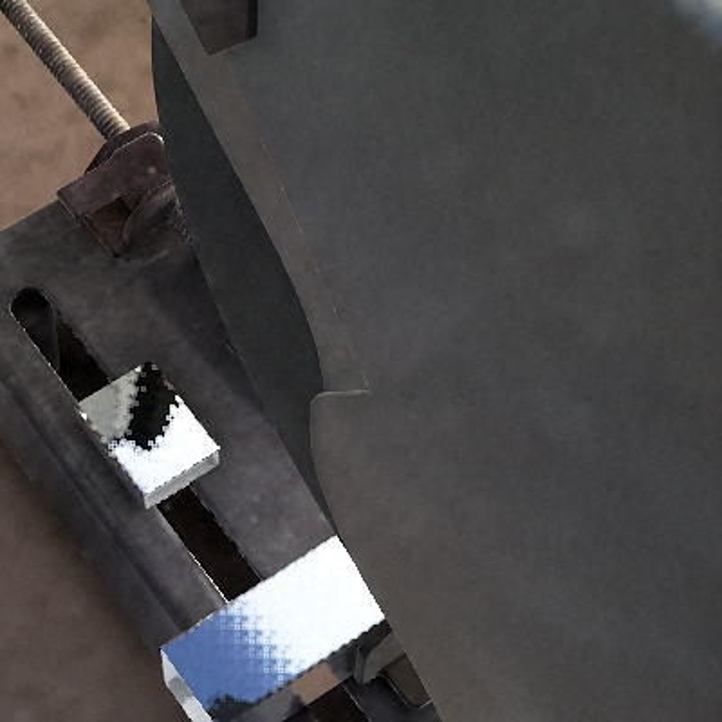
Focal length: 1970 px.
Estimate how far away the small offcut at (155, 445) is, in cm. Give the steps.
Physical span ≈ 5.2 cm
Edge pixels: (110, 383), (185, 485)
Apparent span = sqrt((185 - 110)^2 + (485 - 383)^2) = 127 px
Distance from the camera = focal length * physical span / apparent span = 1970 * 5.2 / 127 = 80.7 cm
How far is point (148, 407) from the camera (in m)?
0.80
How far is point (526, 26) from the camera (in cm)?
27.6
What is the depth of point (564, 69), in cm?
27.3
